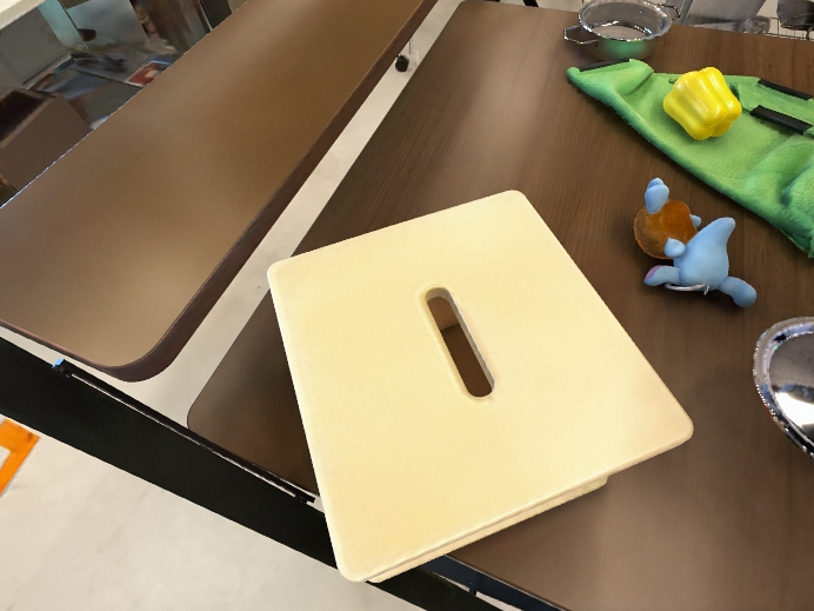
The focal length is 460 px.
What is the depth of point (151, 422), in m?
0.278
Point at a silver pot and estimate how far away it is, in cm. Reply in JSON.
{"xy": [636, 32], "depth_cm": 55.1}
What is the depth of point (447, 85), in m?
0.515
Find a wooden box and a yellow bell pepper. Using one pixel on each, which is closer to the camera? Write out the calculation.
Wooden box: pixel (528, 372), depth: about 19.9 cm
Yellow bell pepper: pixel (709, 106), depth: about 40.2 cm
Comparison: 19.9 < 40.2
Closer: wooden box
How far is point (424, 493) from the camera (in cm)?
17.3
